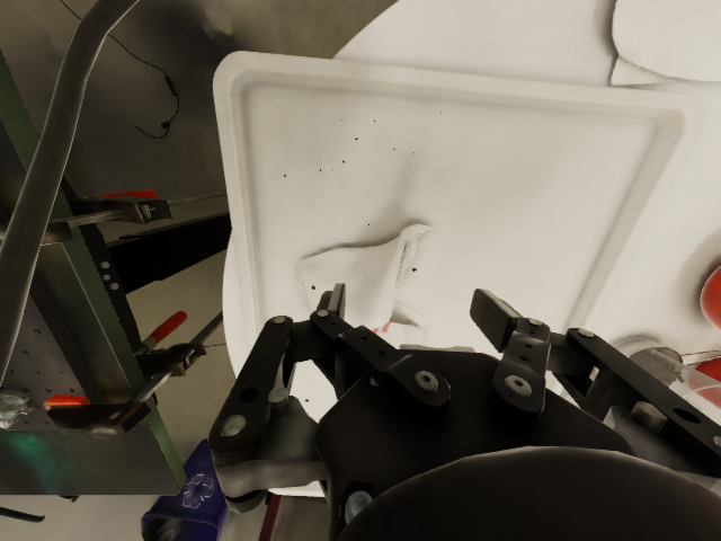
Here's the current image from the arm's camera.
Between the spot at pixel (237, 26) and the spot at pixel (441, 322), what's closest to the camera? Tell me briefly.
It's the spot at pixel (441, 322).
Between the spot at pixel (0, 392) and the spot at pixel (391, 427), what's closest to the camera? Tell me briefly.
It's the spot at pixel (391, 427).
Between the spot at pixel (168, 221) and the spot at pixel (473, 102), what's closest to the camera? Tell me briefly.
It's the spot at pixel (473, 102).
For this image, determine the depth of the spot at pixel (457, 76). Tell me briefly.
Estimated at 20.6 cm.
Estimate the distance that separates the spot at pixel (441, 322) and the spot at pixel (237, 26). Tell me briefly.
It's about 110.1 cm.
Say how far the spot at pixel (391, 427) is from the spot at pixel (457, 76). Tell me briefly.
Close to 26.8 cm.
Taking depth into account, what's the distance between the spot at pixel (473, 102) and the spot at pixel (168, 221)? Tell me briefly.
It comes to 119.9 cm.
